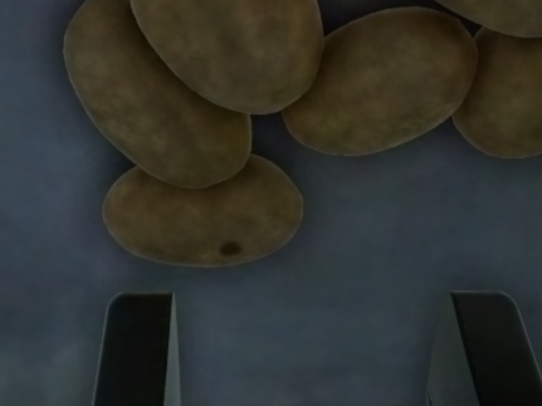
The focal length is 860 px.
From where the picture was taken, the point at [502, 11] is about 3 inches away.
The scene depth at the point at [374, 179] is 4 inches.
The Euclidean distance from the point at [93, 290] to the point at [127, 307] measures 1 inch.
The camera sees the point at [93, 290] at a depth of 4 inches.
In this image, the depth of the point at [452, 304] is roughly 3 inches.
The point at [151, 127] is at a depth of 3 inches.
The direct distance between the point at [452, 304] and the point at [279, 123] works out to 1 inch.
The point at [127, 307] appears at a camera distance of 3 inches.
